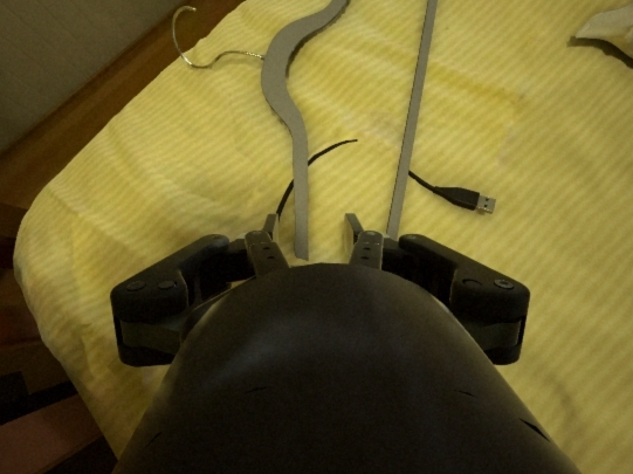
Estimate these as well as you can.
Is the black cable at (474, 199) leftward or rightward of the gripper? It's right for the black cable at (474, 199).
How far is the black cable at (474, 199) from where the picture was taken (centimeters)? 24.0 centimetres or so.
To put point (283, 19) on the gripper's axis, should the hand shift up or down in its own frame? Move the gripper up.
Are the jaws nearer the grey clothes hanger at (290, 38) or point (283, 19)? The grey clothes hanger at (290, 38) sits closer.
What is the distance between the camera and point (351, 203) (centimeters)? Depth: 25.2 centimetres.
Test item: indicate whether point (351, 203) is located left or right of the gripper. Right, that's it.
